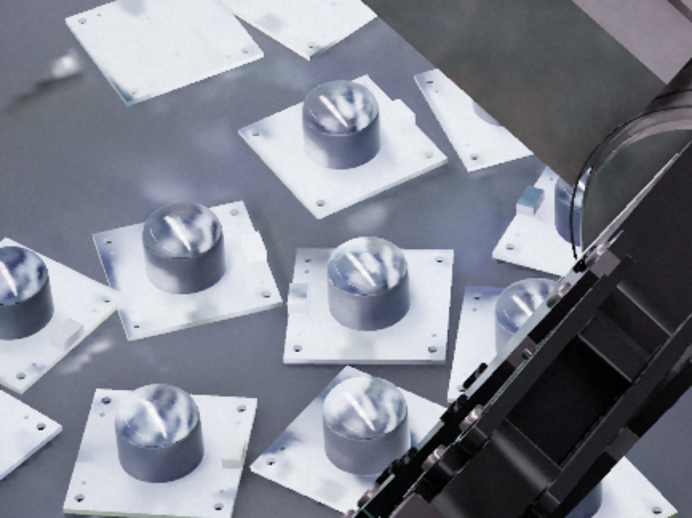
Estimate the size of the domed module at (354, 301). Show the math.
Actual size ≈ 4.2 cm
Edges: (287, 296), (448, 308)
Apparent size = √((448 - 287)² + (308 - 296)²) = 161 px
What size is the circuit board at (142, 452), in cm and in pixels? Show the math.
Actual size ≈ 4.2 cm
Edges: (81, 443), (242, 468)
Apparent size = √((242 - 81)² + (468 - 443)²) = 163 px
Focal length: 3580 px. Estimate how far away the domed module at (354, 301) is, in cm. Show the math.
Depth = focal length · actual size / apparent size = 3580 · 4.2 / 161 = 93.4 cm
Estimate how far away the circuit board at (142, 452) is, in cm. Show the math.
Depth = focal length · actual size / apparent size = 3580 · 4.2 / 163 = 92.2 cm
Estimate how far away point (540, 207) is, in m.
0.949
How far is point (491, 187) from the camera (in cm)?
96.0
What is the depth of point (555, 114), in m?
0.683
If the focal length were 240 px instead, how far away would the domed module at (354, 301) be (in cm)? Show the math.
Depth = focal length · actual size / apparent size = 240 · 4.2 / 161 = 6.3 cm
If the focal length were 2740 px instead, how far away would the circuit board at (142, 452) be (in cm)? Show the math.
Depth = focal length · actual size / apparent size = 2740 · 4.2 / 163 = 70.6 cm
